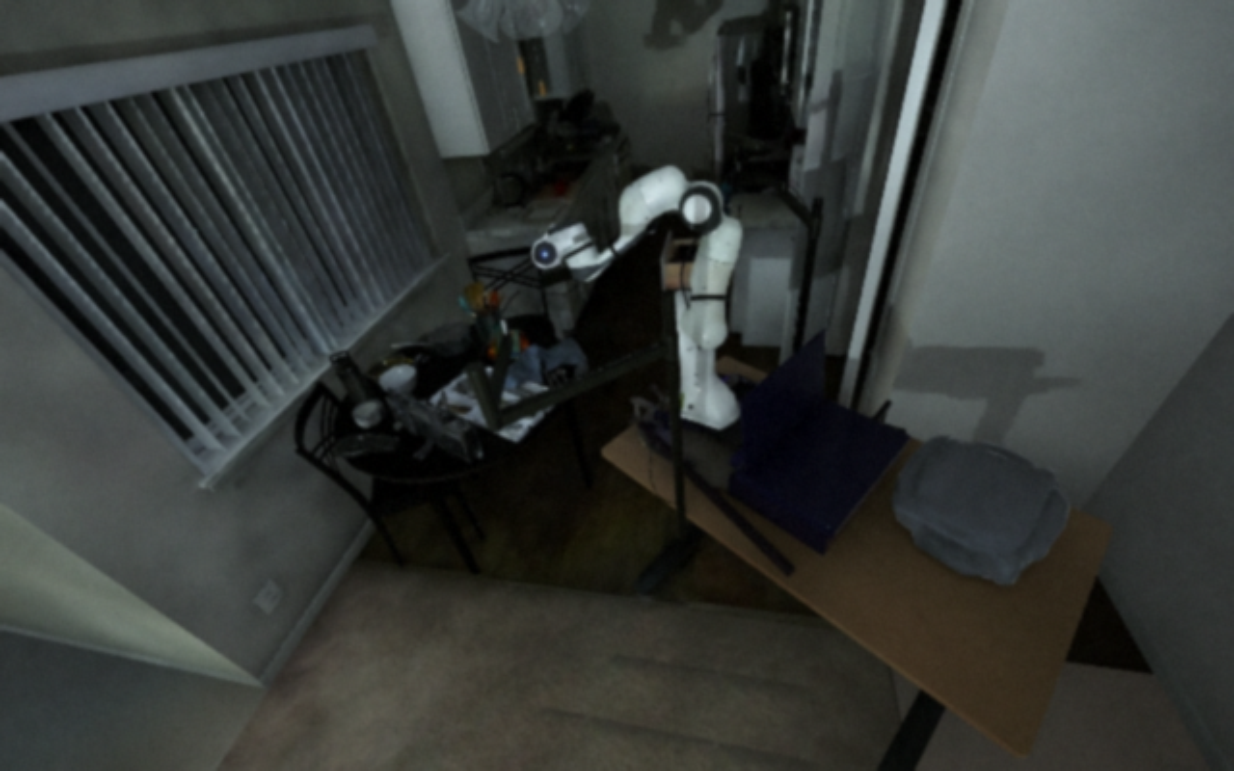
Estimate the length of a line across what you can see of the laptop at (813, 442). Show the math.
True size ≈ 39.3 cm
Endpoints: (761, 380), (862, 500)
Size in the image = √((862 - 761)² + (500 - 380)²) = 157 px
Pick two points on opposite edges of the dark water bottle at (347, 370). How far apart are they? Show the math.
True size ≈ 23.3 cm
Endpoints: (336, 353), (365, 400)
Size in the image = √((365 - 336)² + (400 - 353)²) = 55 px
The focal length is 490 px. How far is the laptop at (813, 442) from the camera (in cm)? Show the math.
Distance from the camera = focal length · true size / size in the image = 490 · 39.3 / 157 = 122.7 cm
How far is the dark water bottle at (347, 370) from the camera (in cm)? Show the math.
Distance from the camera = focal length · true size / size in the image = 490 · 23.3 / 55 = 207.6 cm
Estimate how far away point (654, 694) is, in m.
1.804
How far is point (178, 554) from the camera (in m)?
1.651
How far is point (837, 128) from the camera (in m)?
2.249
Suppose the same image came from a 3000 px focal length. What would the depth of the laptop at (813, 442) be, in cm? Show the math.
Distance from the camera = focal length · true size / size in the image = 3000 · 39.3 / 157 = 751.0 cm
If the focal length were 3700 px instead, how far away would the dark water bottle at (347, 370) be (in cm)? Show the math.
Distance from the camera = focal length · true size / size in the image = 3700 · 23.3 / 55 = 1567.5 cm
